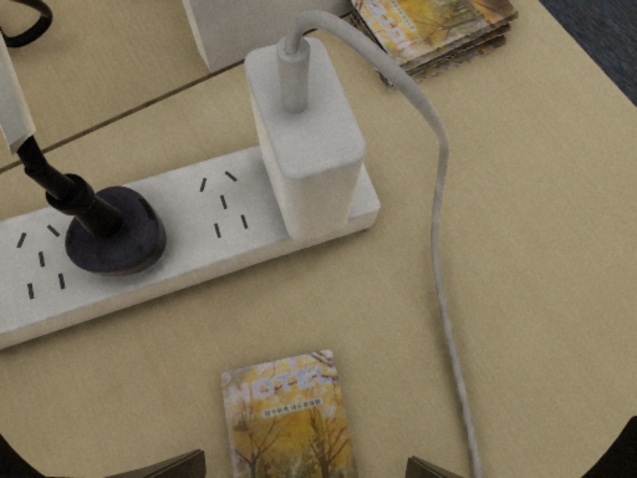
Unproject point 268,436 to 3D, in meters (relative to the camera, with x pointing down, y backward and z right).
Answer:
(0.089, -0.188, -0.023)

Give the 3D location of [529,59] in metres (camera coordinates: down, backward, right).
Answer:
(-0.111, -0.257, 0.131)

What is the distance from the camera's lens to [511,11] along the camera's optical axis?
24.8 centimetres

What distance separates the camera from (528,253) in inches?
8.68

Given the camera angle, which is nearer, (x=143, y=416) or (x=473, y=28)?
(x=143, y=416)

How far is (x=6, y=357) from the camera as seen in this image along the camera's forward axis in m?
0.196

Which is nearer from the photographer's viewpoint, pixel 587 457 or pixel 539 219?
pixel 587 457

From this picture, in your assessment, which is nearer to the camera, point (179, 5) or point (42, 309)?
point (42, 309)

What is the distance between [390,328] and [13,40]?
0.256 m

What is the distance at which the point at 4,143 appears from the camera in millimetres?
227

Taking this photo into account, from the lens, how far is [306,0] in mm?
235

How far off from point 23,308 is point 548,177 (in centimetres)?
26.9

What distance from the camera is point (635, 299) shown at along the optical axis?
21.5 cm

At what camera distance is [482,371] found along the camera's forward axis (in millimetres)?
202

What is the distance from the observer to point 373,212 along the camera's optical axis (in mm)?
196

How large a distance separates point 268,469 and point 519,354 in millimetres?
131

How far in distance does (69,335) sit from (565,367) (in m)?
0.241
